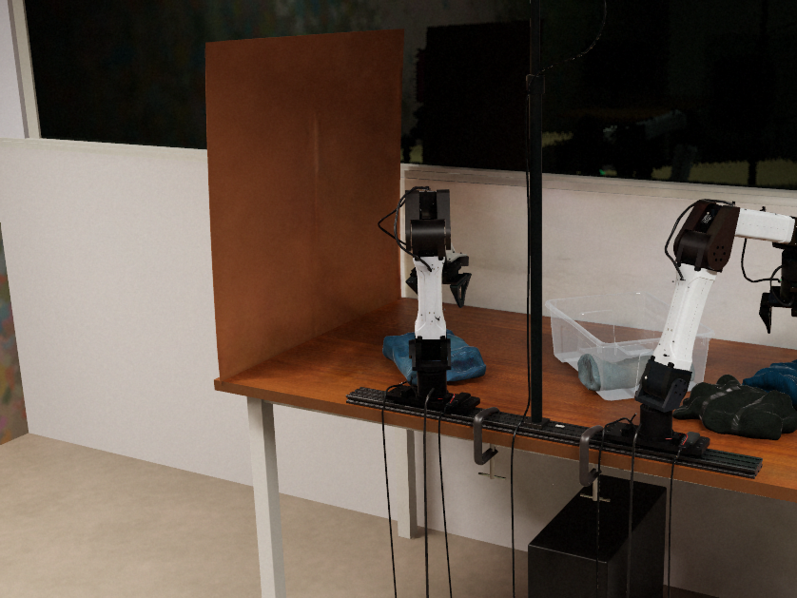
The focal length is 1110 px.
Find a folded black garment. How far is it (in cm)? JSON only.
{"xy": [764, 412], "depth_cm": 220.0}
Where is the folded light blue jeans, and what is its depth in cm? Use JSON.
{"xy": [585, 376], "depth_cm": 250.5}
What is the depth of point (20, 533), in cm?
344.0
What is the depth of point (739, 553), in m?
2.969
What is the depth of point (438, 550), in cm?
330.3
